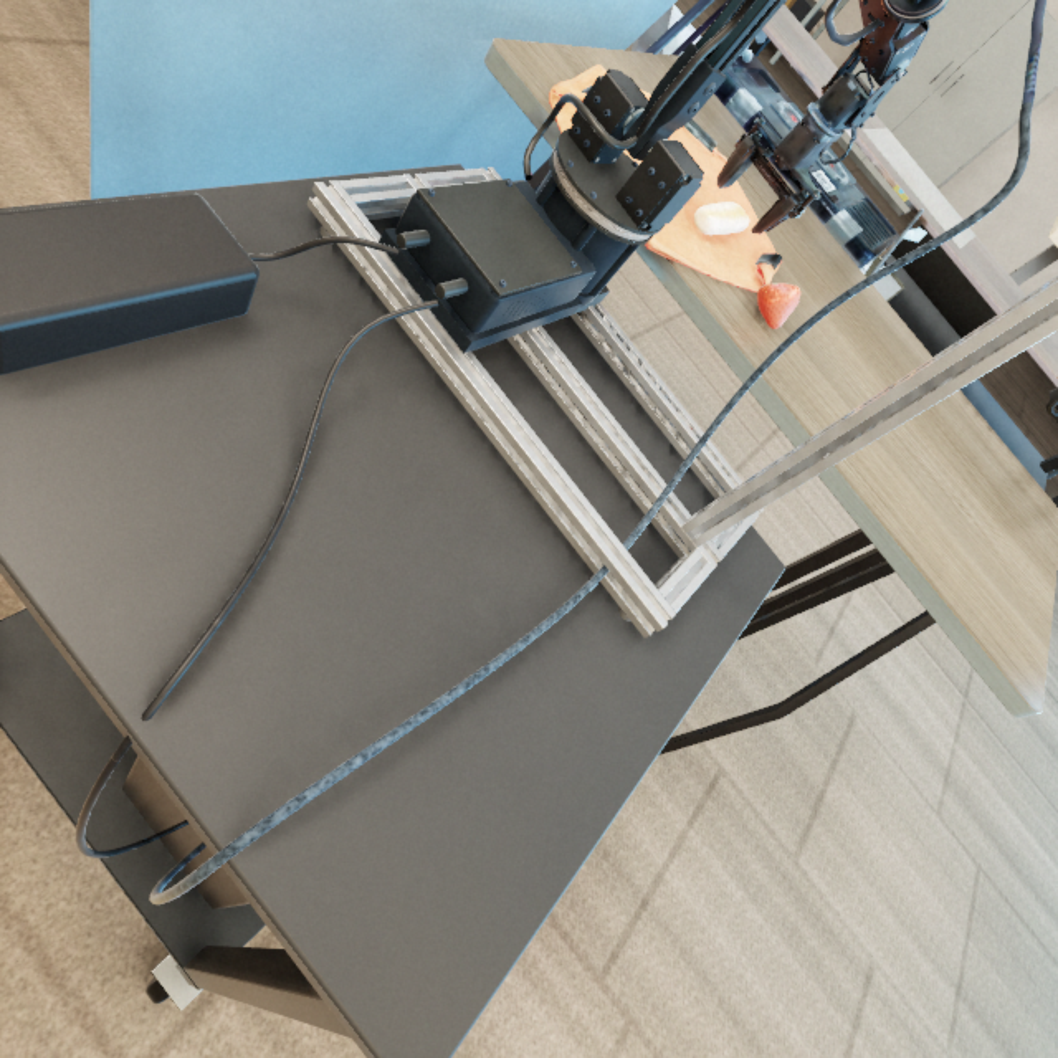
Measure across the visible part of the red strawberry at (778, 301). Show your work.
True size: about 4.2 cm
Endpoints: (778, 283), (778, 326)
Size in pixels = 326 - 283 = 43 px
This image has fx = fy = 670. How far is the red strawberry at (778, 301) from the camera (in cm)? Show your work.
Depth = focal length * true size / size in pixels = 670 * 4.2 / 43 = 65.4 cm
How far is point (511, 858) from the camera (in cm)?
34.4
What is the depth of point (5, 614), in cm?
87.6
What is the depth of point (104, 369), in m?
0.347
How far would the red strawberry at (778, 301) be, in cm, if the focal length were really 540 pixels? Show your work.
Depth = focal length * true size / size in pixels = 540 * 4.2 / 43 = 52.7 cm
